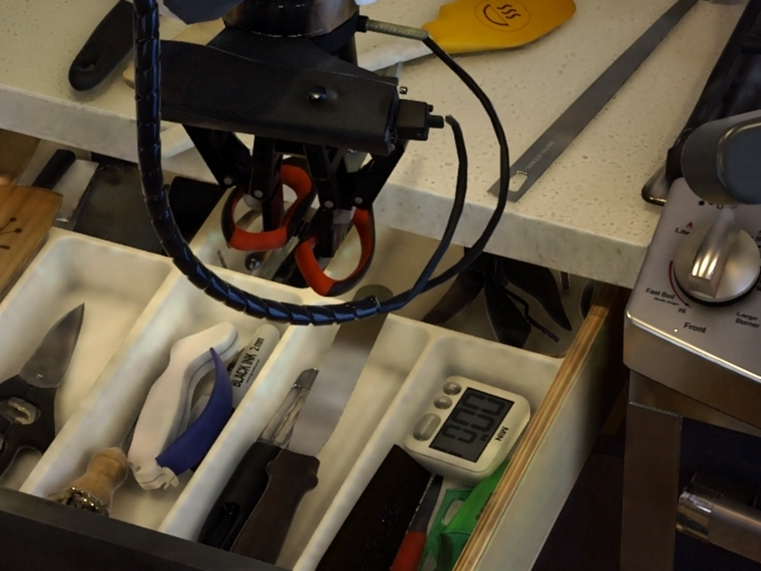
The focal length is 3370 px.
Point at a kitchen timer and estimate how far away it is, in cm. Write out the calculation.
Position in the image: (459, 450)
Edge pixels: (429, 403), (506, 454)
Apparent span = sqrt((506 - 429)**2 + (454 - 403)**2) = 92 px
Physical span ~ 6.4 cm
Depth = focal length * physical span / apparent span = 3370 * 6.4 / 92 = 234.4 cm
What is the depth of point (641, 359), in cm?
208.9
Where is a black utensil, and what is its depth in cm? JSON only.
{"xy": [502, 321], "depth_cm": 225.3}
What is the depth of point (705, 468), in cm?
216.3
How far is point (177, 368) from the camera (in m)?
2.245
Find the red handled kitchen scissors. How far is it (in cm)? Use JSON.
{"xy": [301, 185], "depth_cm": 199.0}
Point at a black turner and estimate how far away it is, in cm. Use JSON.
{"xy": [100, 45], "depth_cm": 225.5}
